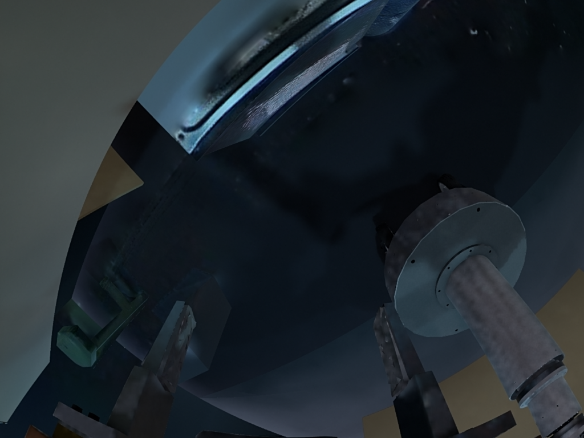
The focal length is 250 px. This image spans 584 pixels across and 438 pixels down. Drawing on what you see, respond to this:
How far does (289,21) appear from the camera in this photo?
304 millimetres

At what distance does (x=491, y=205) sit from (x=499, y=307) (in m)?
0.30

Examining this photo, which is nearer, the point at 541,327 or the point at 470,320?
the point at 541,327

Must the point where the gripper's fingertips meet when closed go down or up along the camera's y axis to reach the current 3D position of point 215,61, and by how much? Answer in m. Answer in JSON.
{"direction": "up", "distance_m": 0.294}

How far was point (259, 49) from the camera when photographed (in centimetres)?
32.5

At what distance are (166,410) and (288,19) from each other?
44.8 cm

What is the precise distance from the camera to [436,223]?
611mm

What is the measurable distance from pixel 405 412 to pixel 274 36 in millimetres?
434

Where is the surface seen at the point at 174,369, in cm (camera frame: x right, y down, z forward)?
(-4.7, 6.0, 8.0)

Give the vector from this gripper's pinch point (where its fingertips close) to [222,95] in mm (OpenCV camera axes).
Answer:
(-106, -240, 249)

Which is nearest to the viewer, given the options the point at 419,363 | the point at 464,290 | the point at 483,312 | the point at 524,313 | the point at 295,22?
the point at 419,363

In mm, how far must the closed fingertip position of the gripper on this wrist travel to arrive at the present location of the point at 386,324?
45

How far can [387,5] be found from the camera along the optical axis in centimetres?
43.3

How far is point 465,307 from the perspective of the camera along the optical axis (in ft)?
1.81

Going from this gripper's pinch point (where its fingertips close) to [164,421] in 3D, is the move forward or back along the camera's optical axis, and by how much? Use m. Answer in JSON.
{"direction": "back", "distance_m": 0.041}

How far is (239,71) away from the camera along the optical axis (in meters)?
0.34

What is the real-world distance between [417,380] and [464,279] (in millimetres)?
703

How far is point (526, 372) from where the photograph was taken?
0.28 m

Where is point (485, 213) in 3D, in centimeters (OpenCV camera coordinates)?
(55.8, -1.6, 58.3)

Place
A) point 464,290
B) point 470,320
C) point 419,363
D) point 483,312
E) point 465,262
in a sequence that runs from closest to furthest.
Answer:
point 419,363 → point 483,312 → point 470,320 → point 464,290 → point 465,262

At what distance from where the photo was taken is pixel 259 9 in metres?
0.30

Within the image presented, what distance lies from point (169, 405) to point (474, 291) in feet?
2.37

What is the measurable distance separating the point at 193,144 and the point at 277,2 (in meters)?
0.27

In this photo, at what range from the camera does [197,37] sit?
318 millimetres

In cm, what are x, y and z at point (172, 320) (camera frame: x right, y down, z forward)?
(-5.1, 4.3, 9.4)

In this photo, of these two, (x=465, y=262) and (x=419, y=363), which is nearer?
(x=419, y=363)

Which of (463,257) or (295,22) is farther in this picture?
(463,257)
